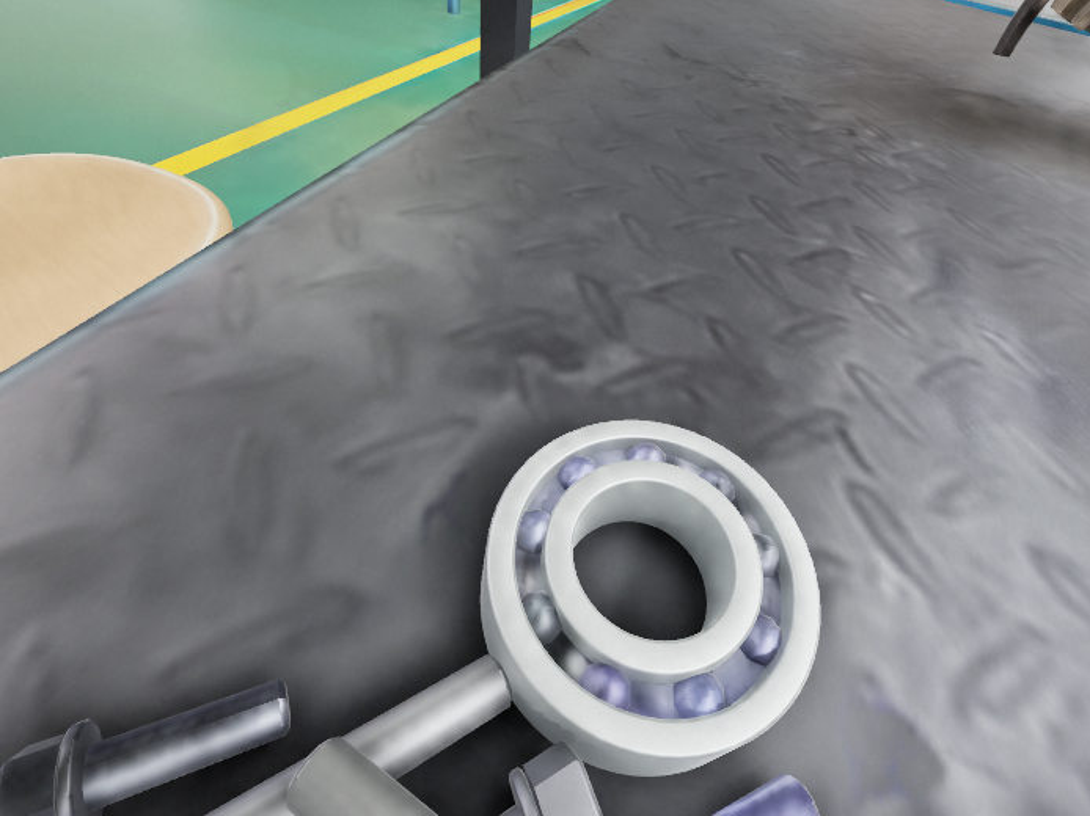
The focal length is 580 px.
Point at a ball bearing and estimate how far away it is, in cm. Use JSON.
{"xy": [649, 724], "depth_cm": 7.2}
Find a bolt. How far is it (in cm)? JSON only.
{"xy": [68, 771], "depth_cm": 6.3}
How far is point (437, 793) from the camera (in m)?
0.076
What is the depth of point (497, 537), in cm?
8.6
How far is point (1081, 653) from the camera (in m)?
0.105
